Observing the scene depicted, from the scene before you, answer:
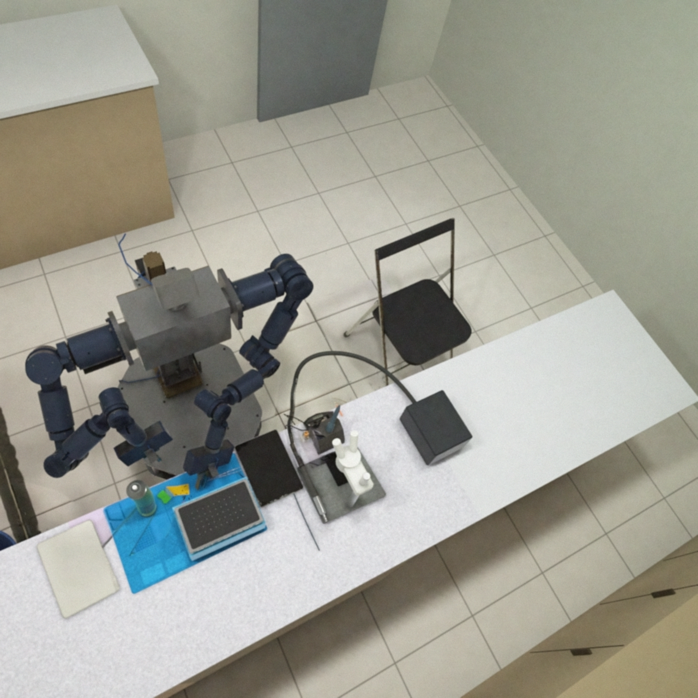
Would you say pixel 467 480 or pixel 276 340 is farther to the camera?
pixel 467 480

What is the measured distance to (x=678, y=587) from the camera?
2323mm

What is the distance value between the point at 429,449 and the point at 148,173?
2138 mm

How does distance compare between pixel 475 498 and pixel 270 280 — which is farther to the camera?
pixel 475 498

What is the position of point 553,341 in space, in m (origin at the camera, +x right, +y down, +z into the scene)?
(0.875, -0.032, 2.591)

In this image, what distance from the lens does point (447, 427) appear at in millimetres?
2197

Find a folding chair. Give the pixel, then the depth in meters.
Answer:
(432,321), 2.979 meters

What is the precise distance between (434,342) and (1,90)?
219.4 cm

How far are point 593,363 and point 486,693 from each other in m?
1.412

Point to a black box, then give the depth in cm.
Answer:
(426, 432), 217.5 cm

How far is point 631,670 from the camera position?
1952 mm

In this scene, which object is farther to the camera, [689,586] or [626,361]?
[626,361]

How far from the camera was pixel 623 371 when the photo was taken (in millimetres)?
2571

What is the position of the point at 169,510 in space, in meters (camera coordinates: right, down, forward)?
(-0.603, 0.544, 2.034)

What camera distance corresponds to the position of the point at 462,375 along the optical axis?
244.7cm

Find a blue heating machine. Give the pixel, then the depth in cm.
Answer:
[221, 517], 193.8 cm

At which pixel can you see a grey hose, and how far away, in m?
(325,354), 2.361 m

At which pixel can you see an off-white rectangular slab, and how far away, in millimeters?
(74, 576), 1895 millimeters

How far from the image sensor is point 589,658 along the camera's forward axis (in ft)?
6.836

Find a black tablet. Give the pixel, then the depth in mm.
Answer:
(274, 463), 2157 mm

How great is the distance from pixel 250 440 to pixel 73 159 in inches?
68.06

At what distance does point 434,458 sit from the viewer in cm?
216.4

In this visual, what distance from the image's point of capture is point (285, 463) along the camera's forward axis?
7.094ft
